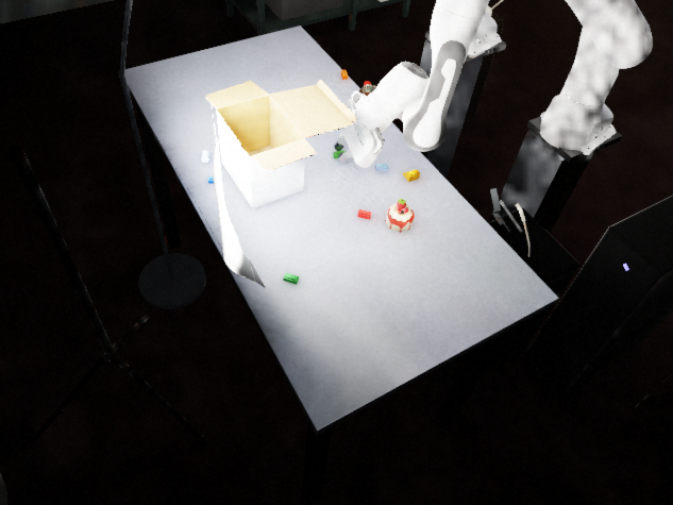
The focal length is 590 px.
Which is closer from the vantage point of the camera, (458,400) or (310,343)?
(310,343)

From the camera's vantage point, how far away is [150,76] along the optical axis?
5.608 feet

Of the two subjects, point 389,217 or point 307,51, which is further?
point 307,51

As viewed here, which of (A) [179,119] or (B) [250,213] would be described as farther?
(A) [179,119]

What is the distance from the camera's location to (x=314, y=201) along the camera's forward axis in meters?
1.449

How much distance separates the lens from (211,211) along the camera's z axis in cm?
140.5

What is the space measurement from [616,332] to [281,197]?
40.58 inches

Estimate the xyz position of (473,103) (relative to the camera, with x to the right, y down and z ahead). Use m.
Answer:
(0.649, -0.704, 2.794)

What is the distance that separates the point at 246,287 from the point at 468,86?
116.1 centimetres

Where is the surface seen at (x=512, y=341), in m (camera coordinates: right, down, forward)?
(0.566, 0.287, 1.895)

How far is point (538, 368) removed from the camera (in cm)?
204.2

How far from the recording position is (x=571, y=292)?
69.30 inches

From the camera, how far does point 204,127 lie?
1589 mm

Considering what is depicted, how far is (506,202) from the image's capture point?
6.168 ft

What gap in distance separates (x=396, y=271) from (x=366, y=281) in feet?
0.246

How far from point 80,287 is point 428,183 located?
889 millimetres

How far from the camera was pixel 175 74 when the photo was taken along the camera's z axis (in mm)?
1721
